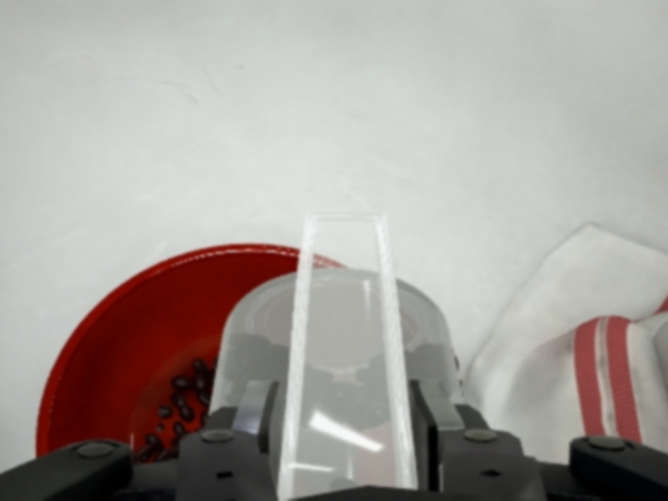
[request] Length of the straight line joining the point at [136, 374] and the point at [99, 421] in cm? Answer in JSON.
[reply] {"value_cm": 2.8}
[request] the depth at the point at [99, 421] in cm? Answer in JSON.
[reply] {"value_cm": 36.3}
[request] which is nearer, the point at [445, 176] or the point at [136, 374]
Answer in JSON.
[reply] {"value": "point at [136, 374]"}
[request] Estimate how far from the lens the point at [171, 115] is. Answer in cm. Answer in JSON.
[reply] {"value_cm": 49.4}
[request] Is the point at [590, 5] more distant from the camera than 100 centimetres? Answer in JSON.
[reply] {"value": false}
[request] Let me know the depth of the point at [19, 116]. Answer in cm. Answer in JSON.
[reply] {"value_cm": 48.3}
